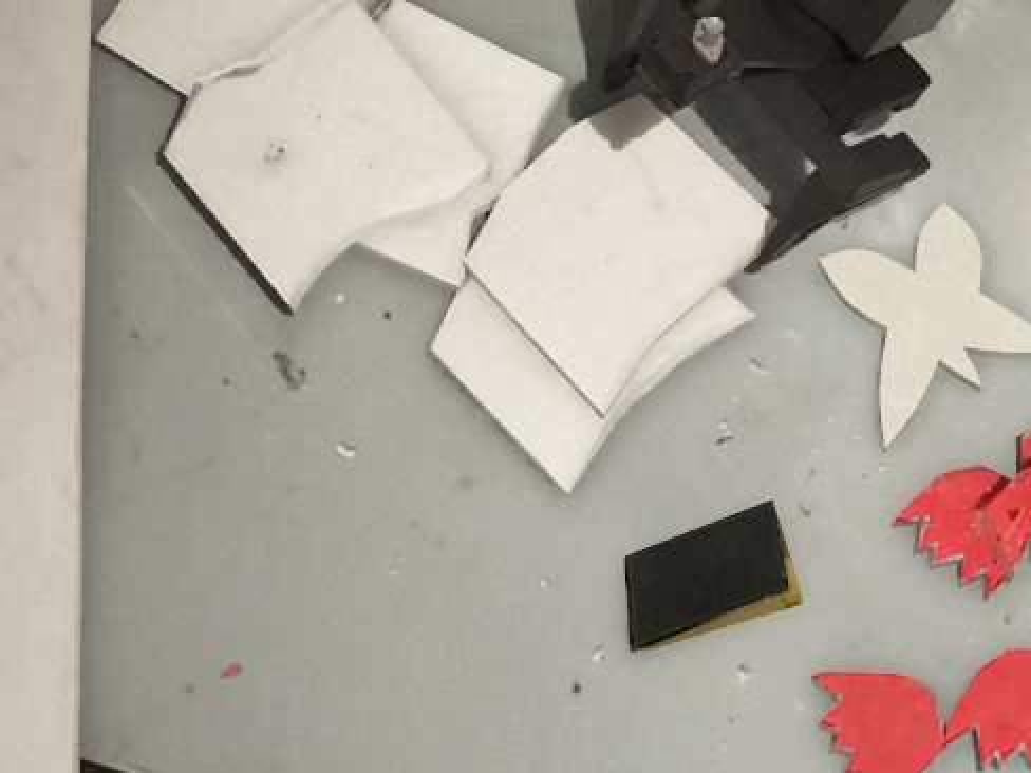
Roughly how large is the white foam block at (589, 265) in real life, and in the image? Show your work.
Physical size ≈ 11.1 cm
Edge pixels: (524, 335), (701, 149)
Size in the image = √((701 - 524)² + (335 - 149)²) = 257 px
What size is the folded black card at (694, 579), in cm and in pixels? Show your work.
Physical size ≈ 7.0 cm
Edge pixels: (627, 600), (787, 552)
Size in the image = √((787 - 627)² + (600 - 552)²) = 167 px
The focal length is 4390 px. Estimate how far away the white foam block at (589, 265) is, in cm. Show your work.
Distance = focal length × physical size / size in the image = 4390 × 11.1 / 257 = 189.6 cm
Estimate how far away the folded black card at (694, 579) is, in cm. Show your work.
Distance = focal length × physical size / size in the image = 4390 × 7.0 / 167 = 184.0 cm
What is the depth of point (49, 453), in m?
1.841
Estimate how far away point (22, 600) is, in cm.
182.4
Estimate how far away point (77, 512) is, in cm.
183.4
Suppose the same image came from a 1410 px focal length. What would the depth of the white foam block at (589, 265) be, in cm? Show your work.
Distance = focal length × physical size / size in the image = 1410 × 11.1 / 257 = 60.9 cm
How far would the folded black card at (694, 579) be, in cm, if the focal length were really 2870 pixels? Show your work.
Distance = focal length × physical size / size in the image = 2870 × 7.0 / 167 = 120.3 cm
